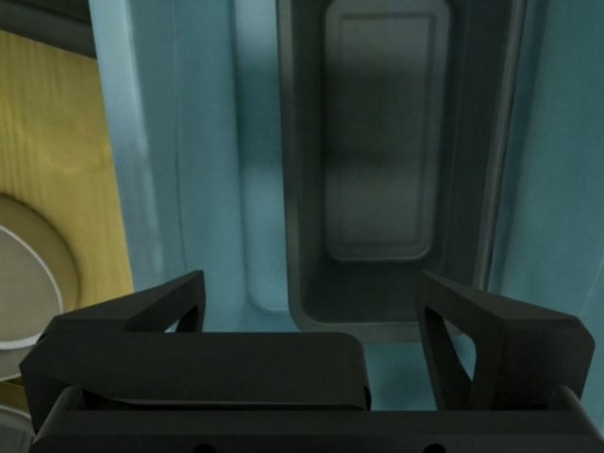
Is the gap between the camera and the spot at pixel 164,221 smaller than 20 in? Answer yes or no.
yes

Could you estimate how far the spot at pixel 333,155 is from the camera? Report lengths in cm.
38.9

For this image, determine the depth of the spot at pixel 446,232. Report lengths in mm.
396

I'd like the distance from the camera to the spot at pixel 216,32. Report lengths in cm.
31.5

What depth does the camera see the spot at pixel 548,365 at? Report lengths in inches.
5.0

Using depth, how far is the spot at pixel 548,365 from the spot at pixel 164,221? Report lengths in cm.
16.3

